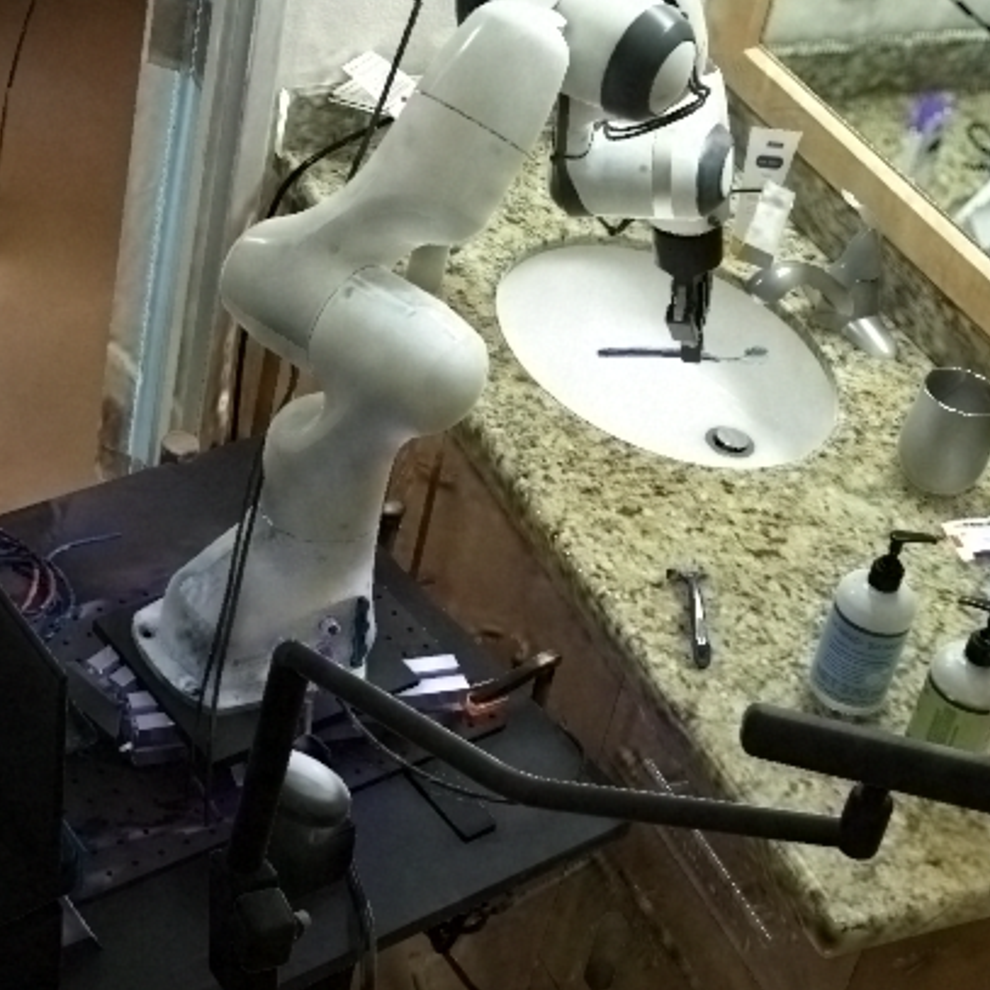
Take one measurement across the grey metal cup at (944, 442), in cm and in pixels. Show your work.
Actual size ≈ 12.5 cm
Opposite edges: (929, 490), (968, 372)
Size in the image = √((968 − 929)² + (490 − 372)²) = 124 px
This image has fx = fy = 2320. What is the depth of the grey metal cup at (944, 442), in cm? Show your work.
Distance from the camera = focal length × actual size ÷ size in the image = 2320 × 12.5 ÷ 124 = 233.9 cm
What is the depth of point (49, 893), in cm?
172.7
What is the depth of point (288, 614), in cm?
200.2
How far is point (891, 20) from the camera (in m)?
2.536
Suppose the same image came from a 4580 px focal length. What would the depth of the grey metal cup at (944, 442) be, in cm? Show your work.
Distance from the camera = focal length × actual size ÷ size in the image = 4580 × 12.5 ÷ 124 = 461.7 cm
